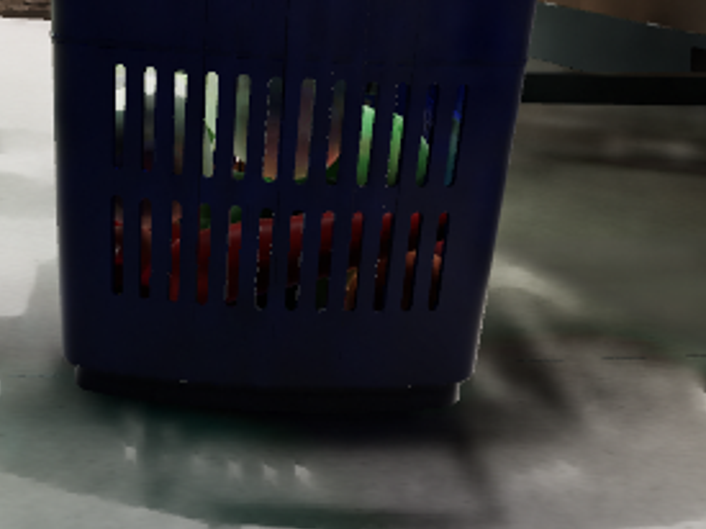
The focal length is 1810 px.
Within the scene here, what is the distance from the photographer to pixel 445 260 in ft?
2.975

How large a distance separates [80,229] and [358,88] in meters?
0.156

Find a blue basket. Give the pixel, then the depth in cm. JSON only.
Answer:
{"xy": [234, 11], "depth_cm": 84.1}

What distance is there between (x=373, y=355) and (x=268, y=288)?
0.066 m

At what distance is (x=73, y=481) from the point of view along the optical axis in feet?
2.631

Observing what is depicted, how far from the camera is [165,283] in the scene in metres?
0.890

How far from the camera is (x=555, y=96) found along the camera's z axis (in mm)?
1856

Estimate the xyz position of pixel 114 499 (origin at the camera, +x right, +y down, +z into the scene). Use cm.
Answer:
(-10.4, 10.3, 78.4)

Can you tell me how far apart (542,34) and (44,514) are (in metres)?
1.906

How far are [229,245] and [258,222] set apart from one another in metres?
0.025

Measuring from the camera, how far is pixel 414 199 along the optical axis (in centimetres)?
88.8

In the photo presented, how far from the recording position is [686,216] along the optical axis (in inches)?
59.48

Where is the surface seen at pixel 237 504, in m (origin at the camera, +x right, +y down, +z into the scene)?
(-0.051, 0.105, 0.790)

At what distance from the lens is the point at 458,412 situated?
94.5 cm

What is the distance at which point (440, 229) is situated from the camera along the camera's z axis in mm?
910
